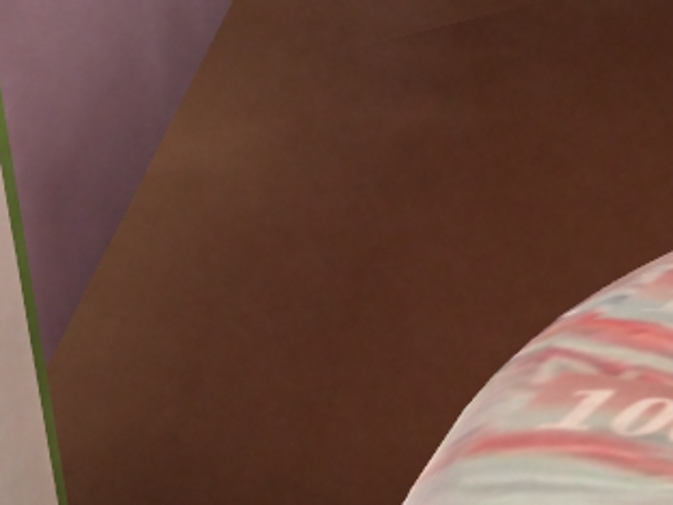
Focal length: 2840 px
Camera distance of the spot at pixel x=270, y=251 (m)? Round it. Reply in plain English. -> Close to 2.5 m.
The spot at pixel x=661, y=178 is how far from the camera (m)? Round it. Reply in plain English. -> 2.6 m, roughly.
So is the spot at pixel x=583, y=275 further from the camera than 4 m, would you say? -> no
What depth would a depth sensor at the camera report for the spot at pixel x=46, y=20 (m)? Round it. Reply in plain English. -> 2.4 m from the camera.
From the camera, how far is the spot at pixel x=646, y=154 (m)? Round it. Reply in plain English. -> About 2.7 m.
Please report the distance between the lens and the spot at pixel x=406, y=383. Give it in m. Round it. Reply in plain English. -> Depth: 2.3 m.
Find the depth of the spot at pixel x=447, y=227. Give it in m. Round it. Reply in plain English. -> I'd estimate 2.6 m.
